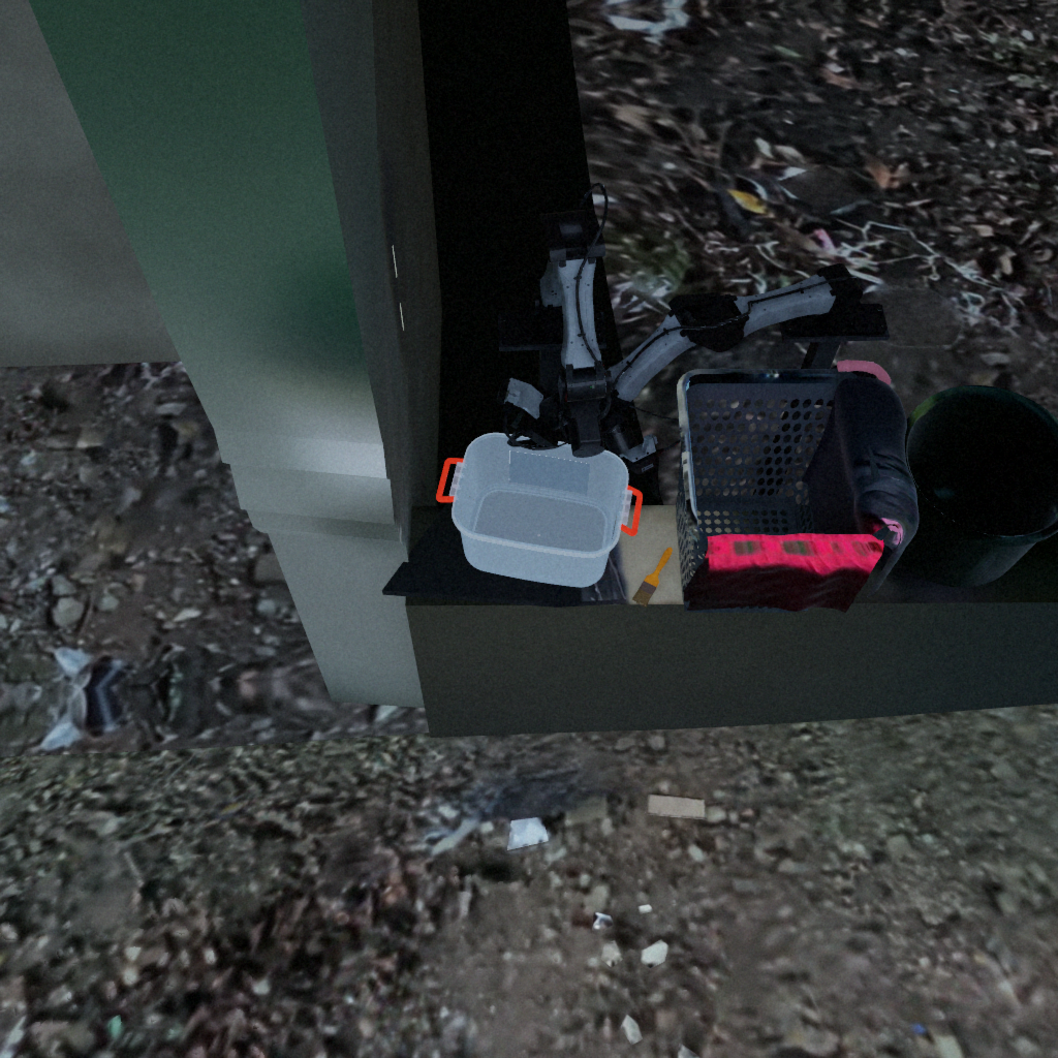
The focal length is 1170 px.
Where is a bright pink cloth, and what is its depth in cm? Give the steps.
Position in the image: (732, 574)
Edge pixels: (696, 571), (869, 573)
Span in the image = √((869 - 696)² + (573 - 571)²) = 173 px
Real span ≈ 29.0 cm
Distance from the camera = focal length · real span / span in the image = 1170 · 29.0 / 173 = 196.1 cm
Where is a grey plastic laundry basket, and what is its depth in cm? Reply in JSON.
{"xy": [706, 383], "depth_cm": 204.6}
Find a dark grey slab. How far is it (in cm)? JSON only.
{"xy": [438, 579], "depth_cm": 224.2}
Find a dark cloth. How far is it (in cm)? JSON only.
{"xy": [851, 509], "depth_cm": 202.0}
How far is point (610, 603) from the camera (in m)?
2.241
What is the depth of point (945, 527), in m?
2.079
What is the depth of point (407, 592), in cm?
222.9
